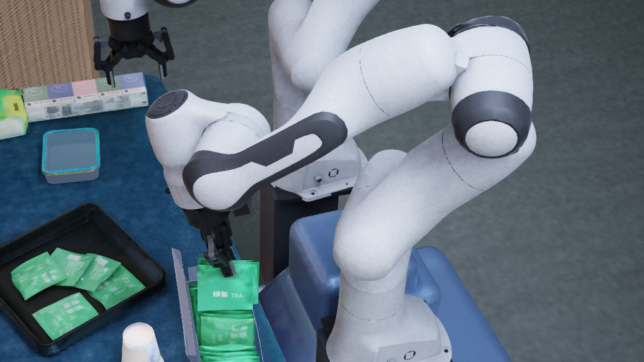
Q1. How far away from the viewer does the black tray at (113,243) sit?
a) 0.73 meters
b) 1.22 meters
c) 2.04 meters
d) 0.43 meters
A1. c

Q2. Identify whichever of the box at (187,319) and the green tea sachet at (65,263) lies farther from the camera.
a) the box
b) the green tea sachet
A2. b

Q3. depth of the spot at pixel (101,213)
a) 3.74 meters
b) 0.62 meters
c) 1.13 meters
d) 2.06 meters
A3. d

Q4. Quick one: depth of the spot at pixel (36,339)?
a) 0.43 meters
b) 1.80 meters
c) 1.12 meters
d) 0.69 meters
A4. b

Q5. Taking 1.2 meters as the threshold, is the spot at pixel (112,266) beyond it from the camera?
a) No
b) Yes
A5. b

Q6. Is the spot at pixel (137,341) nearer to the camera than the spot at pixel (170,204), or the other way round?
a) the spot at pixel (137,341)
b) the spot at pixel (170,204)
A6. a

